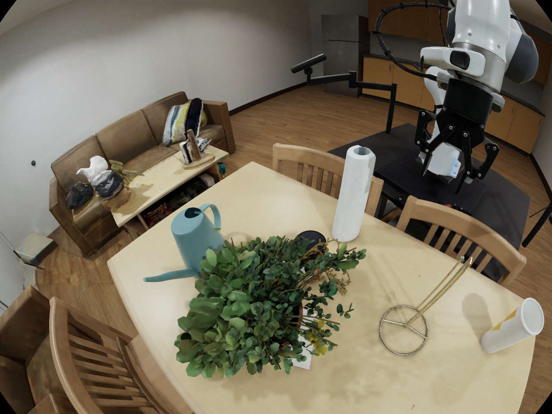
Can you tell me whether the paper towel holder at (469, 261) or the white paper towel roll at (355, 174) is closer to the camera?
Answer: the paper towel holder
Which has the lower depth value, pixel (475, 183) or pixel (398, 379)?
Answer: pixel (398, 379)
Guess how far pixel (439, 188) is from the lens. (in mm)
Answer: approx. 788 millimeters
